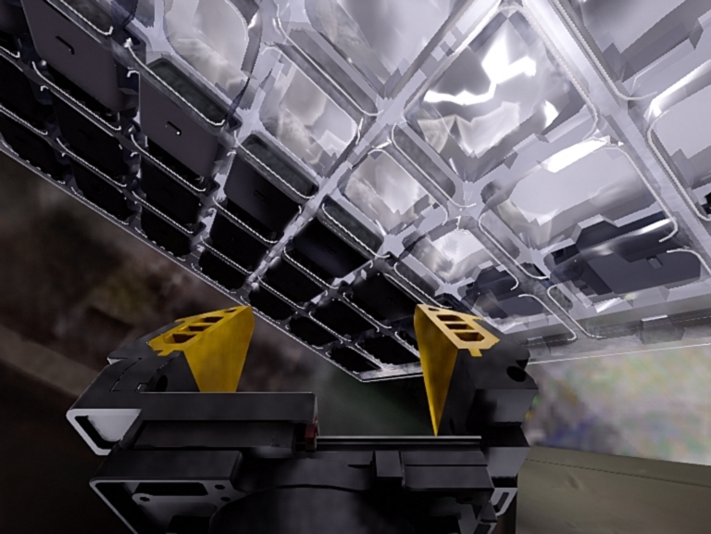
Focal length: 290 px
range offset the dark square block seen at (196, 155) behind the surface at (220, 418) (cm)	9.7
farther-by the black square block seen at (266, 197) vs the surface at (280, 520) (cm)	11.7
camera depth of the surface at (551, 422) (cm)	46.1
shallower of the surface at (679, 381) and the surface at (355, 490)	surface at (355, 490)
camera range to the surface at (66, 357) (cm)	26.1
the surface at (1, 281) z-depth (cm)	25.6
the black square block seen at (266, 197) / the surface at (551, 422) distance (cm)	55.0
